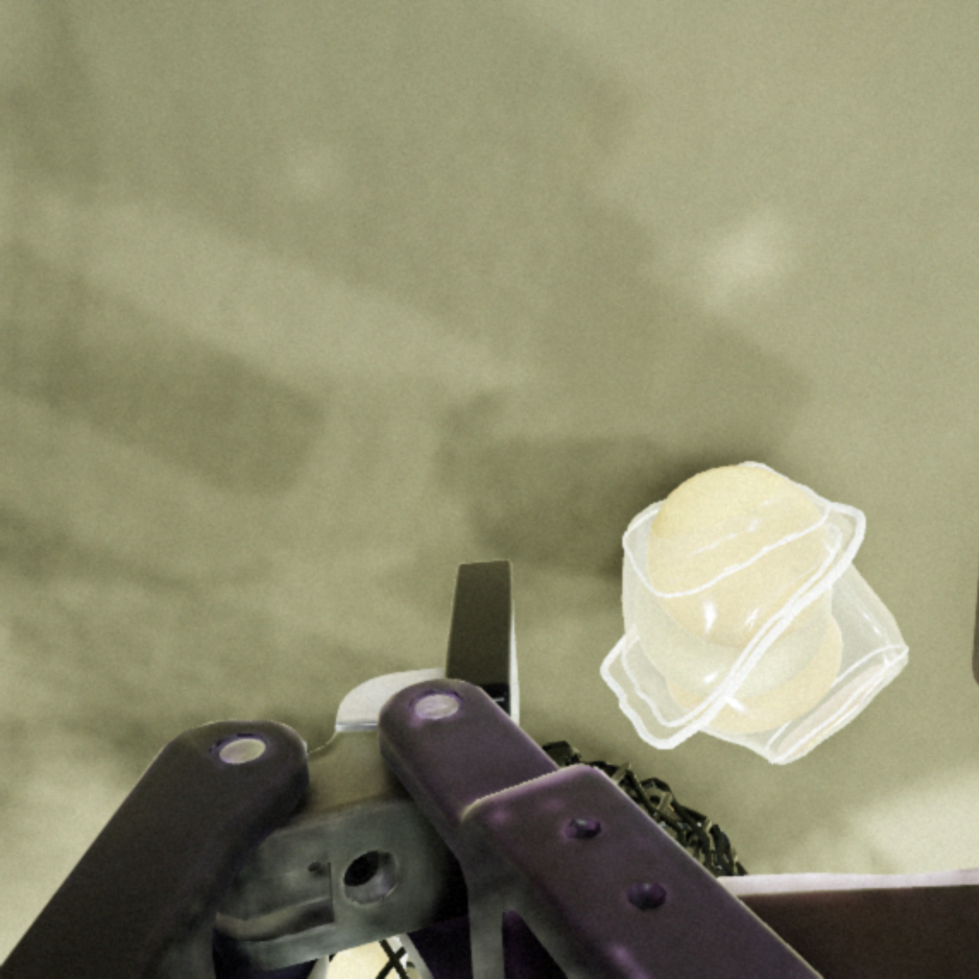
Query: How far forward along the gripper's axis does pixel (952, 355) sit relative to the gripper's fingertips?
Result: 0.9 cm
Query: Could you estimate how far pixel (912, 576) is from the fingertips of the gripper?
Result: 4.0 cm
Query: gripper to pixel (57, 624): go left or go right?
Result: Left
Query: Depth of pixel (57, 624) from the viewer?
Result: 19.3 cm
Query: Homework: in the wrist camera image, how far above or below the gripper axis is pixel (952, 355)?
Result: Up 3.4 cm
Query: In the photo, does pixel (952, 355) appear to the left of the hand? (yes/no)
Result: No
